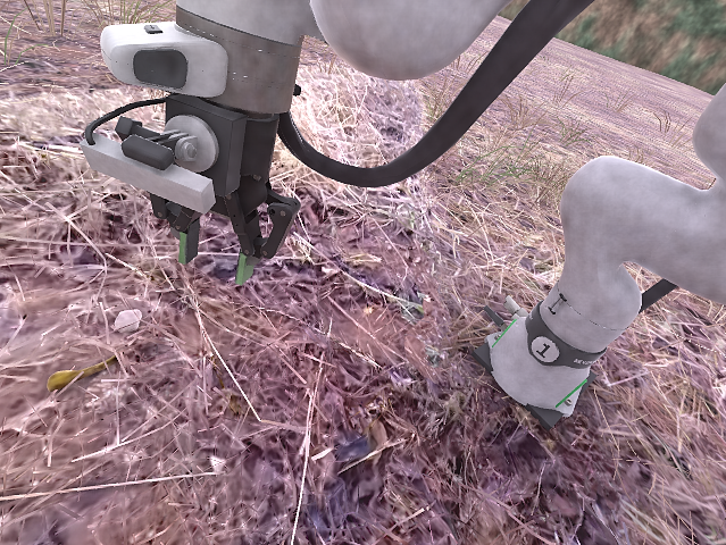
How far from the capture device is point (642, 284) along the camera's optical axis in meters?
1.045

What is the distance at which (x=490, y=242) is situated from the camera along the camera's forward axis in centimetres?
101.5

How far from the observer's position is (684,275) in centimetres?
44.9

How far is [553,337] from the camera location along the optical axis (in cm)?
56.6

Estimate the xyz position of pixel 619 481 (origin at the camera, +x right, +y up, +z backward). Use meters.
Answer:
(0.397, -0.324, -0.576)

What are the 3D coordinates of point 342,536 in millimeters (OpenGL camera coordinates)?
(-23, -296, -417)

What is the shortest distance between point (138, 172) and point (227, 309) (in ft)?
1.147

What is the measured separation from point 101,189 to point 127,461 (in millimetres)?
497

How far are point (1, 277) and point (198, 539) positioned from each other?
476 mm

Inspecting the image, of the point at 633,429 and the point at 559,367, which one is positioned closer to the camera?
the point at 559,367

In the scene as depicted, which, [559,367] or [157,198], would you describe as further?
[559,367]

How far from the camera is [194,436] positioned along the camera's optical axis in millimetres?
450

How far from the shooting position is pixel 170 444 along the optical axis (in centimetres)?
43.4

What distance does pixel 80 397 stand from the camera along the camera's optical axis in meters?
0.425

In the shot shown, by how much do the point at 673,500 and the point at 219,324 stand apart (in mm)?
742

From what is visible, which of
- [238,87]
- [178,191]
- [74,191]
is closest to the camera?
[178,191]

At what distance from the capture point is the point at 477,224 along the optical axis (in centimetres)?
105.1
